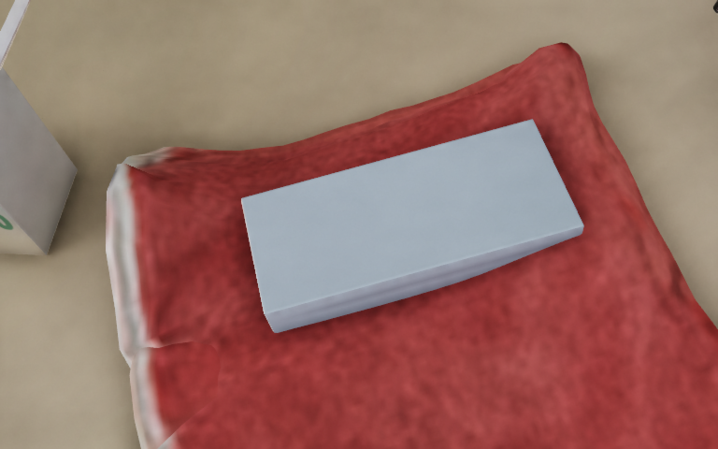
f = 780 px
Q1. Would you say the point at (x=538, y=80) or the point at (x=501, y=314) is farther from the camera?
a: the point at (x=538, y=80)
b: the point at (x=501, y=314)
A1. a: the point at (x=538, y=80)

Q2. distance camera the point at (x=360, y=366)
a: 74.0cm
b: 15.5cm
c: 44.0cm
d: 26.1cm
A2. d: 26.1cm

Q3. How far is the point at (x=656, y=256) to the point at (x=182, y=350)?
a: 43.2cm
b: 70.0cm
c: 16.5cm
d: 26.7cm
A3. c: 16.5cm

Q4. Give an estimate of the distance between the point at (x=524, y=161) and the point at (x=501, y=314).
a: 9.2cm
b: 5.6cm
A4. b: 5.6cm

